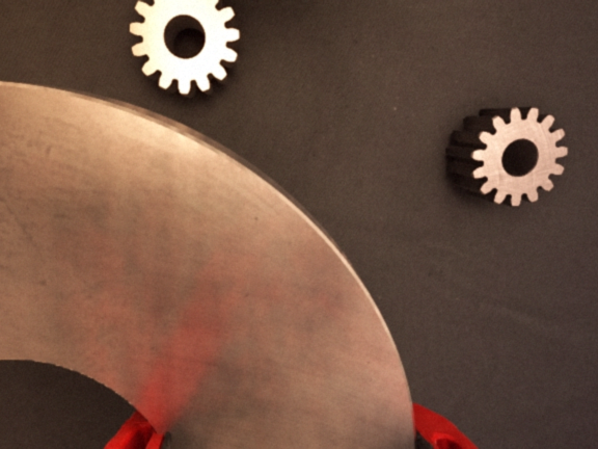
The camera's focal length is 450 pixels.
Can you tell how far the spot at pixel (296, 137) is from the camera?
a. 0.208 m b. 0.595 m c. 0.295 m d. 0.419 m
a
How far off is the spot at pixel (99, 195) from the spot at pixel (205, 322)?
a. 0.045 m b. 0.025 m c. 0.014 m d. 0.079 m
b
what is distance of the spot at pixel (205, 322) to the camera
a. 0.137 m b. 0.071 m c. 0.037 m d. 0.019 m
b
